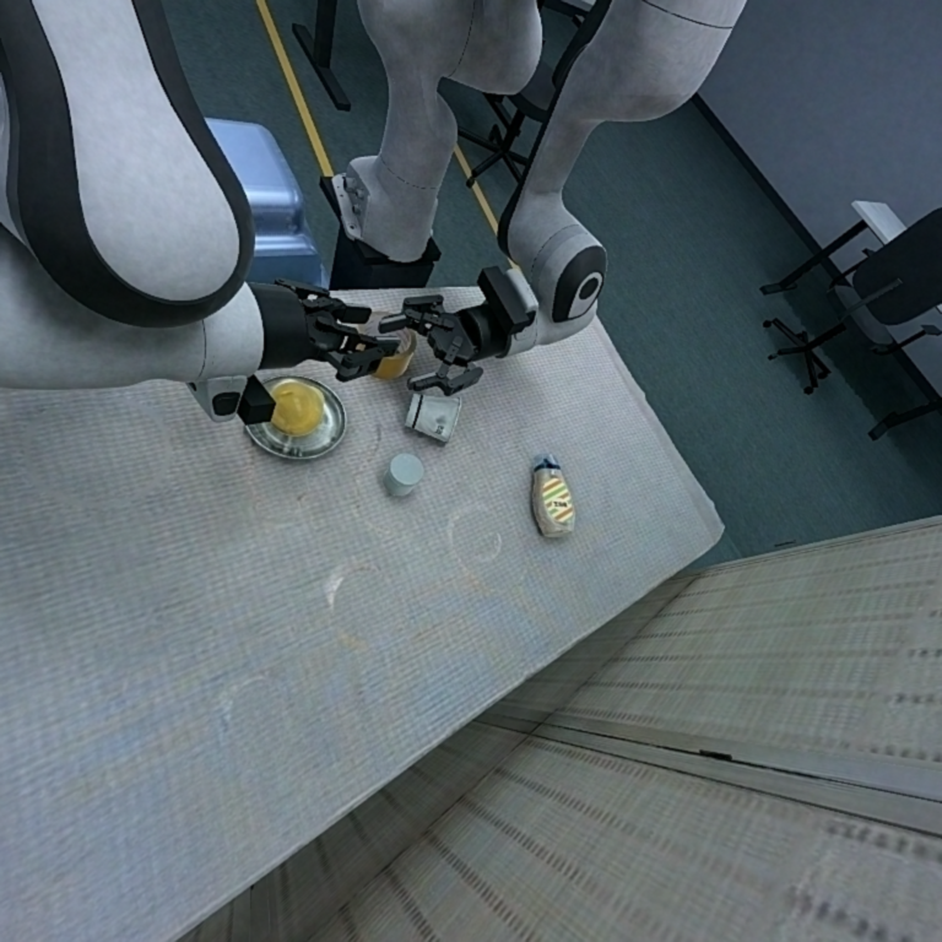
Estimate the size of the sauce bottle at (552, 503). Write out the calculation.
Actual size: about 12.7 cm
Edges: (542, 463), (561, 537)
Size in pixels = sqrt((561 - 542)^2 + (537 - 463)^2) = 76 px
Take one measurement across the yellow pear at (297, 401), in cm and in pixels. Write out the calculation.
Actual size: about 7.1 cm
Edges: (297, 382), (297, 436)
Size in pixels = 436 - 382 = 54 px
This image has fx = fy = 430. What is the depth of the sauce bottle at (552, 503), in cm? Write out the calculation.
Distance from the camera = focal length * actual size / size in pixels = 430 * 12.7 / 76 = 71.9 cm
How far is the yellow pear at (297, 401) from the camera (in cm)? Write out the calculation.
Distance from the camera = focal length * actual size / size in pixels = 430 * 7.1 / 54 = 56.5 cm
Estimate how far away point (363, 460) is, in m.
0.64
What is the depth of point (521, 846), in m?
0.49
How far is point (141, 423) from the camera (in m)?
0.54
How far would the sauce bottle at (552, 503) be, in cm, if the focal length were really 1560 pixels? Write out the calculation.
Distance from the camera = focal length * actual size / size in pixels = 1560 * 12.7 / 76 = 260.7 cm
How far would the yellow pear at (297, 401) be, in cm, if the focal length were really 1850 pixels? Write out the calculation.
Distance from the camera = focal length * actual size / size in pixels = 1850 * 7.1 / 54 = 243.2 cm
